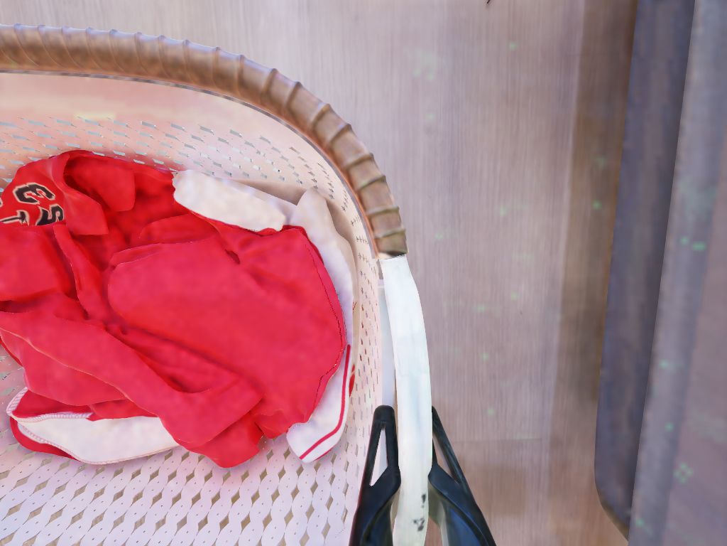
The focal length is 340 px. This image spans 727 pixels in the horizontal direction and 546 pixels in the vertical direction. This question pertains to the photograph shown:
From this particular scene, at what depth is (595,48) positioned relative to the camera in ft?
0.805

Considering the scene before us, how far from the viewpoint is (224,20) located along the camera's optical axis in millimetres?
241

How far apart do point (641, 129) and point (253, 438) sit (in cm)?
30.7

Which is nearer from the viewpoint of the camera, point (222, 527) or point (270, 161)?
point (270, 161)

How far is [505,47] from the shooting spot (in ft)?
0.803

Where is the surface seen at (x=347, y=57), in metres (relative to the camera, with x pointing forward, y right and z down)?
(0.245, -0.012, -0.156)

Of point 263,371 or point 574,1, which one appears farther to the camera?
point 574,1

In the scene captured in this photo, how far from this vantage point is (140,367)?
0.185 metres

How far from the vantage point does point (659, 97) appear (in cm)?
18.1

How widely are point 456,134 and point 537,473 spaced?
0.301m

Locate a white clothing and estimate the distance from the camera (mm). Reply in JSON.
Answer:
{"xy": [212, 193], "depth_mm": 189}

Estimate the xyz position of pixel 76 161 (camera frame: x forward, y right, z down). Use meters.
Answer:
(0.190, -0.161, -0.063)

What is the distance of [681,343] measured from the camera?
6.01 inches

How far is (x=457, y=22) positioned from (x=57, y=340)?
0.316 metres

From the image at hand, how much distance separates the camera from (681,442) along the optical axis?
154mm

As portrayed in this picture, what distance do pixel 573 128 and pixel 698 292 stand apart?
161 millimetres

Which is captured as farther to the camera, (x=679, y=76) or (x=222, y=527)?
(x=222, y=527)

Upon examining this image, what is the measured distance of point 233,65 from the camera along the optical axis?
90 mm
